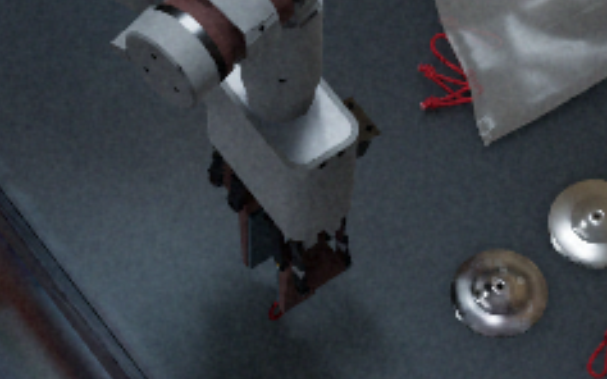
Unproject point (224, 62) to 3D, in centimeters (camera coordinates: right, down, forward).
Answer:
(-3.7, -5.8, 189.9)

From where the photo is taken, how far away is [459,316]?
2.25 meters

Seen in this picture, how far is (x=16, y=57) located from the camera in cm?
232.6

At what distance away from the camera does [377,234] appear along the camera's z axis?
2.27 meters

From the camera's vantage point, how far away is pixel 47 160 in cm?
229.6

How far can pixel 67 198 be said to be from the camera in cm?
228.5

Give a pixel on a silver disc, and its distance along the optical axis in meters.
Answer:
[590, 247], 2.265 meters

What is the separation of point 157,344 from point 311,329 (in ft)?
0.28

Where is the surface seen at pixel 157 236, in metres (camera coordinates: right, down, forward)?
(-0.080, 0.026, 2.274)

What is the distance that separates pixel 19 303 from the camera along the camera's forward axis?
10.099 feet

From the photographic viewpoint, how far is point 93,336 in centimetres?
225.0

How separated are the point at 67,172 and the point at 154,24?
40.9 centimetres

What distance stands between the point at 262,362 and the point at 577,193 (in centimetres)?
20.1

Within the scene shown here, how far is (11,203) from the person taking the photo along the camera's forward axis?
2.29 metres
